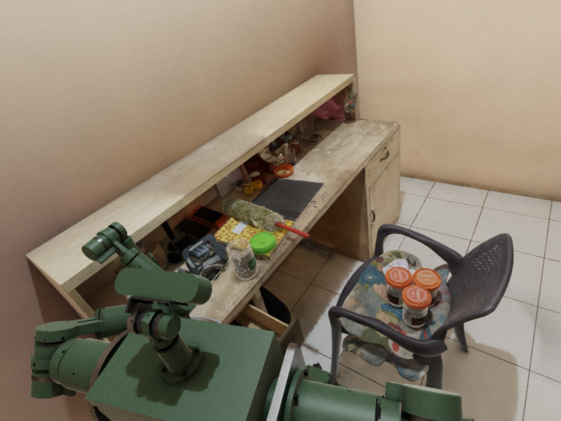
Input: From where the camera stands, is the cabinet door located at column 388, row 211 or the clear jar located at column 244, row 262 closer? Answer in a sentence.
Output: Of the cabinet door located at column 388, row 211 and the clear jar located at column 244, row 262, nearest the camera position is the clear jar.
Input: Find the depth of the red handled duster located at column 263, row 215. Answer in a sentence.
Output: The red handled duster located at column 263, row 215 lies at roughly 1.42 metres from the camera.
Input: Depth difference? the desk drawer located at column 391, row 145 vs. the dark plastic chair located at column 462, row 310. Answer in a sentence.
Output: Measured from the camera, the desk drawer located at column 391, row 145 sits behind the dark plastic chair located at column 462, row 310 by 0.98 metres.
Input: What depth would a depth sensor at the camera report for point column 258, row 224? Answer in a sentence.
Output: The distance from the camera to point column 258, row 224 is 1.43 metres.
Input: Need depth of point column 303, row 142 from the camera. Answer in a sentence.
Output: Point column 303, row 142 is at a depth of 2.15 metres.
